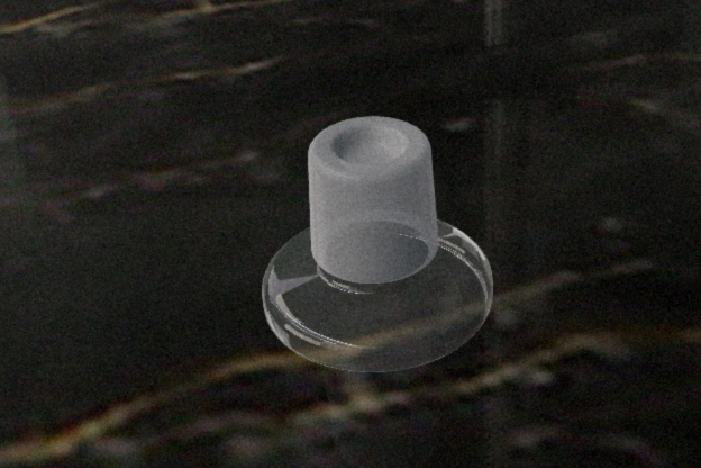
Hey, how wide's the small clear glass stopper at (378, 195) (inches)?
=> approx. 1.2 in
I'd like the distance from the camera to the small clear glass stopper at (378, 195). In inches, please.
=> approx. 7.5 in
